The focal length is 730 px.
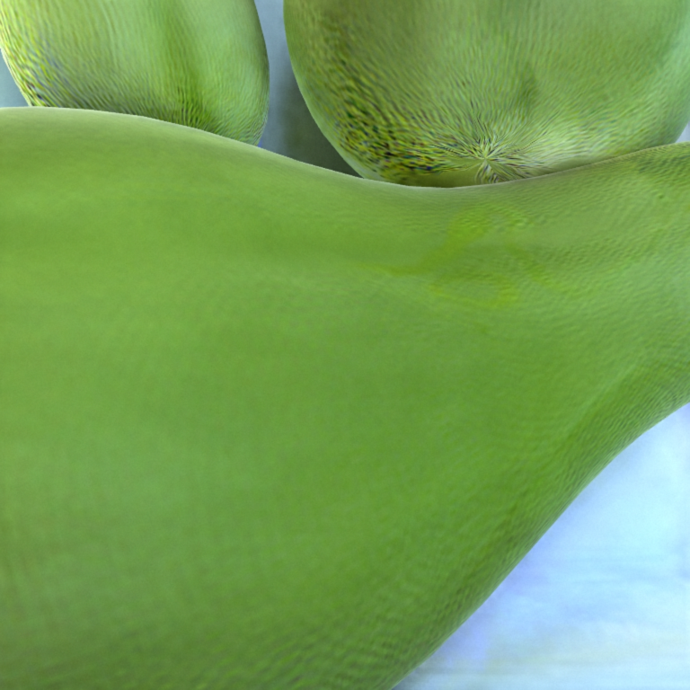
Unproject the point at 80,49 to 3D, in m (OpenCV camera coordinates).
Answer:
(-0.031, -0.034, 0.085)

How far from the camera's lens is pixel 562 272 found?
7.0 cm

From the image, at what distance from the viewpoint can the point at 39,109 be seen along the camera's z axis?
66 millimetres

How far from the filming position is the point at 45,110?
6.5 cm

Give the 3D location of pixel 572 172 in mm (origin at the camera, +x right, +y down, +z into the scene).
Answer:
(26, -19, 82)

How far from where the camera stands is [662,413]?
0.076 m

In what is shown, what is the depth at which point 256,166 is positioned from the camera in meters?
0.065

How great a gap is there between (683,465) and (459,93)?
0.064m

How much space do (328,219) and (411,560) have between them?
1.14 inches

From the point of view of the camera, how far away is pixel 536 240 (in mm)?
73

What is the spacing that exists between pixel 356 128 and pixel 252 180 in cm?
2.9

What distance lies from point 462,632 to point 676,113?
6.6 cm

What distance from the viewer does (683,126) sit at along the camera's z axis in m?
0.093

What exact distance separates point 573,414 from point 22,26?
7.6 cm

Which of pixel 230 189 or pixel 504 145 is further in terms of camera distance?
pixel 504 145

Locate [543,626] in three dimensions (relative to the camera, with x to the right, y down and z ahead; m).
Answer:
(0.023, 0.032, 0.084)

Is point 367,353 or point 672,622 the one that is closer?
point 367,353

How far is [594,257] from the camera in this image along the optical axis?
0.236ft

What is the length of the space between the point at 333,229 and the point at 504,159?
2.9 cm

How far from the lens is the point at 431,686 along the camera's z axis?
0.074 meters

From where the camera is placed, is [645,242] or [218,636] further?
[645,242]
